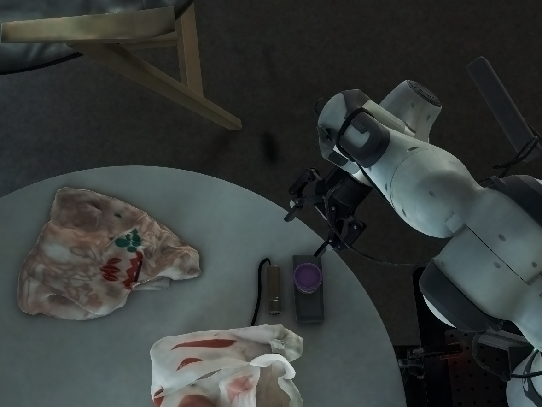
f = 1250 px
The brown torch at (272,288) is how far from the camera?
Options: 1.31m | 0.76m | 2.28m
2.28m
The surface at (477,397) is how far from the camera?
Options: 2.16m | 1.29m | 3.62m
2.16m
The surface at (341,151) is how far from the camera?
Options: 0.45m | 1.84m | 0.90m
1.84m
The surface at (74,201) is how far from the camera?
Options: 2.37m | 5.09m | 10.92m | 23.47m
2.37m
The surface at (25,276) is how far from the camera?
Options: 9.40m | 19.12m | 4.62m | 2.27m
2.27m
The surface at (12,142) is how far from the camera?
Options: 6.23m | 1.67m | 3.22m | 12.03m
3.22m
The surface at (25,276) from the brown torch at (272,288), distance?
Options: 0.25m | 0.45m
0.45m
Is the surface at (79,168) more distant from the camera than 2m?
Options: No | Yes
Yes
